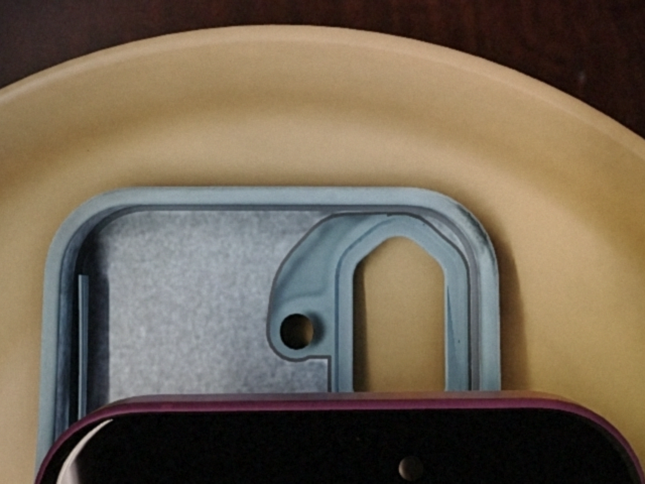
From the lens, point x=73, y=152 is about 12.8 cm away.
The distance between the lens and point x=8, y=279 is 13.4 cm.
From the lens, point x=343, y=19 is about 14.5 cm away.
Point x=129, y=6 sits 14.7 cm from the camera.
